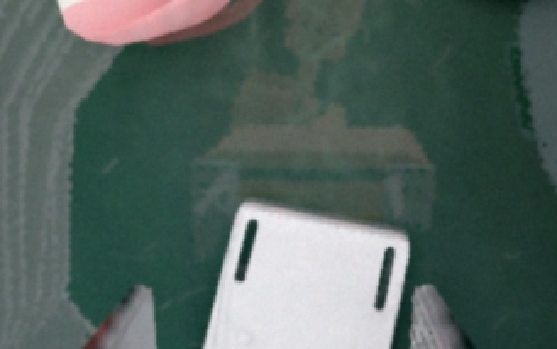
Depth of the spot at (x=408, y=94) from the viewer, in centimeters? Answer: Its depth is about 22.3 centimeters.
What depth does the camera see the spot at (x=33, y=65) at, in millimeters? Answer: Its depth is about 232 millimeters.
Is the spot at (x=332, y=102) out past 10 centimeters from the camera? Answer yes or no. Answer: Yes.
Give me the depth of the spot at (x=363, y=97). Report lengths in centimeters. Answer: That's 22.4 centimeters.
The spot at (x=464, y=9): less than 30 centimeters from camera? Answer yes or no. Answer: Yes.
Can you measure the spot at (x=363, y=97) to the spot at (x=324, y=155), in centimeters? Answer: roughly 2.5 centimeters
